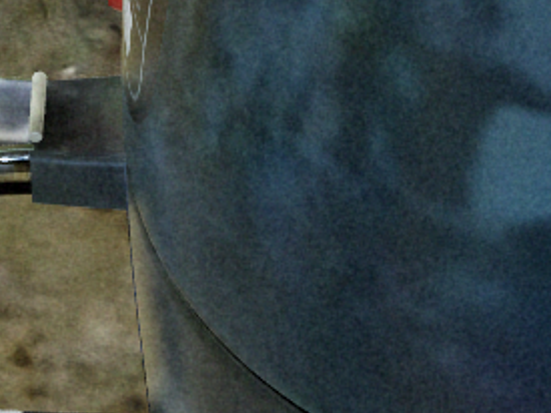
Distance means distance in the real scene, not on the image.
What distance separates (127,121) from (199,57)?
58 mm

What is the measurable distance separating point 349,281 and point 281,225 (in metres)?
0.018

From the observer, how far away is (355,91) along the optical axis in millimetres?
729

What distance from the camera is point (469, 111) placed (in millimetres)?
716

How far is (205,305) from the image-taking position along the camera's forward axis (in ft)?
2.585

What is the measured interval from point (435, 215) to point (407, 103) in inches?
0.87

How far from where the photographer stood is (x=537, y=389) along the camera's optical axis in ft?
2.428

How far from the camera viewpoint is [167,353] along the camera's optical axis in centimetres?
81.8

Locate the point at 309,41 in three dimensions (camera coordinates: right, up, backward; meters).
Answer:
(0.006, 0.030, -0.733)

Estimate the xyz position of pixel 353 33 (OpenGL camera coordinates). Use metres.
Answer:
(0.014, 0.031, -0.724)

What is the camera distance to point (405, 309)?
74.4cm

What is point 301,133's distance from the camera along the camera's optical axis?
74.2cm

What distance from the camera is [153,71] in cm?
78.7

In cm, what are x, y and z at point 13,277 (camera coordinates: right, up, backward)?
(-6.9, -1.9, -105.5)

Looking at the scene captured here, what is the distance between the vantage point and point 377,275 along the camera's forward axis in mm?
744
